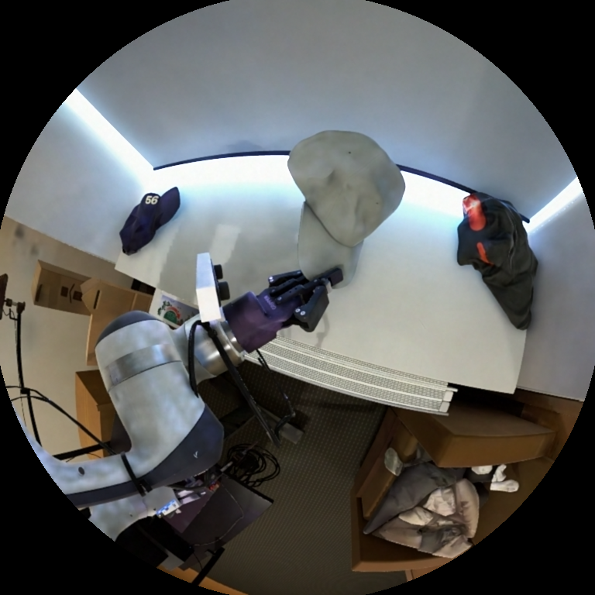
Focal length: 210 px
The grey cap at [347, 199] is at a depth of 22 centimeters.
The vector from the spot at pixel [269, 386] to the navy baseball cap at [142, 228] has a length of 102 centimeters.
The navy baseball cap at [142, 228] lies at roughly 46 centimeters from the camera.
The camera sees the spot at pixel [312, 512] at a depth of 90 centimeters.
